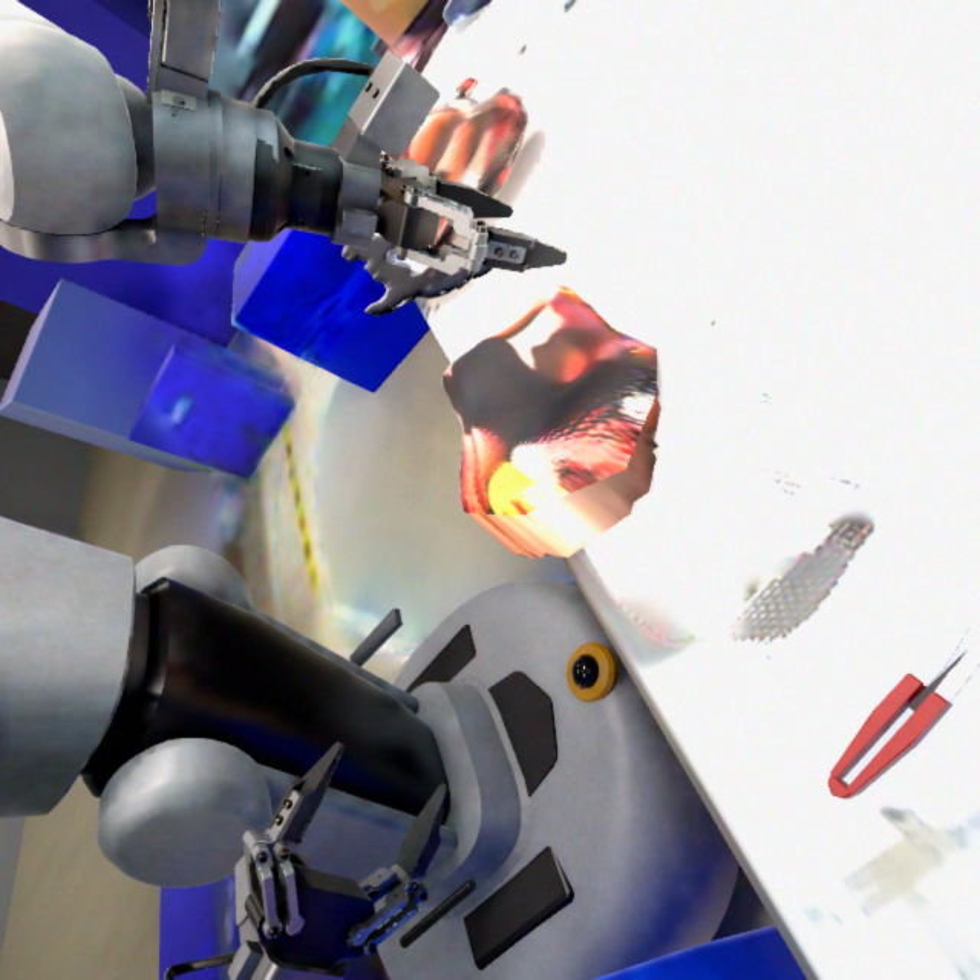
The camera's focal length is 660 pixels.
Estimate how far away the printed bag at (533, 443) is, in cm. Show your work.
True size ≈ 20.1 cm
Edge pixels: (462, 500), (655, 349)
Apparent size = √((655 − 462)² + (500 − 349)²) = 245 px
Depth = focal length × true size / apparent size = 660 × 20.1 / 245 = 54.1 cm
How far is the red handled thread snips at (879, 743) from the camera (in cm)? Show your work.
True size ≈ 9.4 cm
Edge pixels: (833, 794), (967, 649)
Apparent size = √((967 − 833)² + (794 − 649)²) = 197 px
Depth = focal length × true size / apparent size = 660 × 9.4 / 197 = 31.5 cm
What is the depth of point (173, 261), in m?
0.383
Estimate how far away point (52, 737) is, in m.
0.458
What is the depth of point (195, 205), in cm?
35.4
